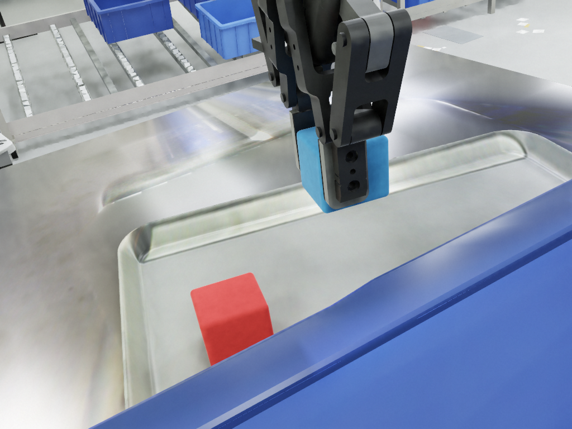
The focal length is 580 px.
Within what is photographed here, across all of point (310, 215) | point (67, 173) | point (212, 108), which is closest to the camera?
point (310, 215)

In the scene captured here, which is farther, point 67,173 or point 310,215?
point 67,173

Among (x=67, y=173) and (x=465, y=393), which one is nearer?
(x=465, y=393)

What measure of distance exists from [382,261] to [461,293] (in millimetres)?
254

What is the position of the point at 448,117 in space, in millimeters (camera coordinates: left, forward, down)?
(-166, 588, -99)

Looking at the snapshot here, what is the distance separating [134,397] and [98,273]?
0.151m

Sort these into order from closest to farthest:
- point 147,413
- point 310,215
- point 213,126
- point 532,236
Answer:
1. point 147,413
2. point 532,236
3. point 310,215
4. point 213,126

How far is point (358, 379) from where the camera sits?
141 mm

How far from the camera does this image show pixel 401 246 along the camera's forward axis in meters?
0.414

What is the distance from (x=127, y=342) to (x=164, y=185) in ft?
0.736

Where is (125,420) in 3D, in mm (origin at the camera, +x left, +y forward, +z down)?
(36, 130, 46)

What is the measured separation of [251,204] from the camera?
465 mm

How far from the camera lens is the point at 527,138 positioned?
0.495 meters

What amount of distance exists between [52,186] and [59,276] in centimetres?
16.0

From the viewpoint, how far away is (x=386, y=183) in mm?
300

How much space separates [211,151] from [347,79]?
1.280 ft

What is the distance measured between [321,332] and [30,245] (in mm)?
408

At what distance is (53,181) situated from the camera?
58.0 cm

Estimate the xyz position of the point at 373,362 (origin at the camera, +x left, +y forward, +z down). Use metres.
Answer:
(-0.022, 0.142, 0.036)

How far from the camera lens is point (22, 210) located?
1.767 feet

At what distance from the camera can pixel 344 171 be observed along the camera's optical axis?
271 mm

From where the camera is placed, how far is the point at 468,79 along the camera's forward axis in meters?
0.664
